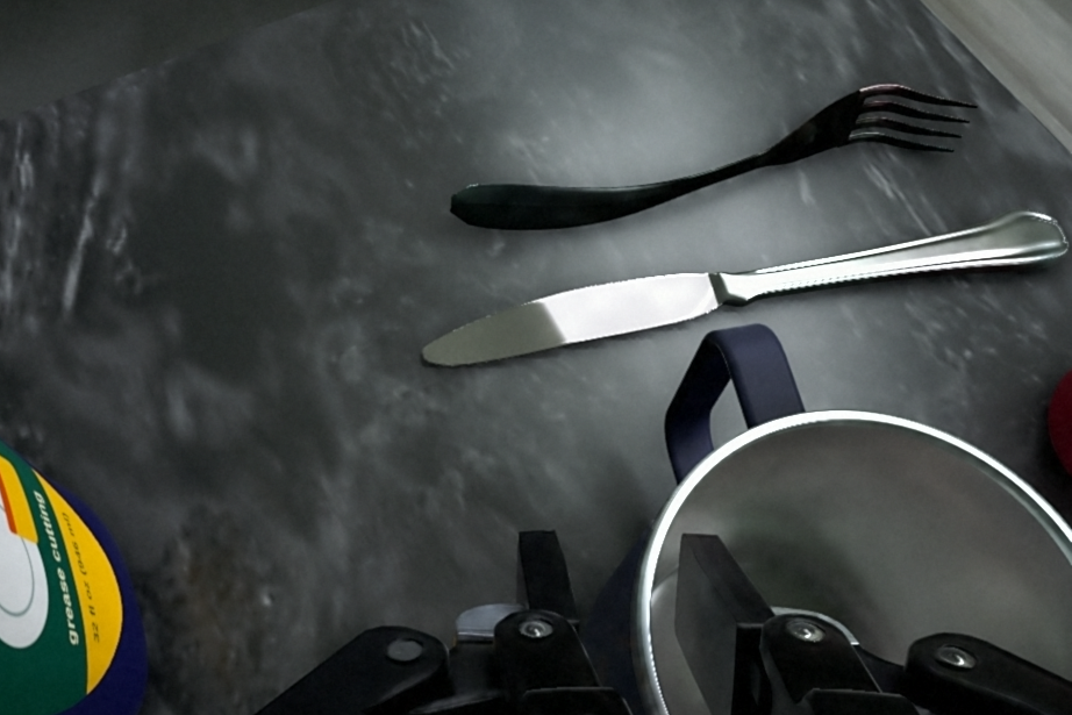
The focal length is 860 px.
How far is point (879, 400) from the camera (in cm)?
28.2
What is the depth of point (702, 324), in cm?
29.3
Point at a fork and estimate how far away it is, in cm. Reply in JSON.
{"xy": [495, 214], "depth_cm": 29.7}
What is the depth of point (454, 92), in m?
0.335
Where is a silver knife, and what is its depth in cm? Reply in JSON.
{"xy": [583, 312], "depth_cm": 29.1}
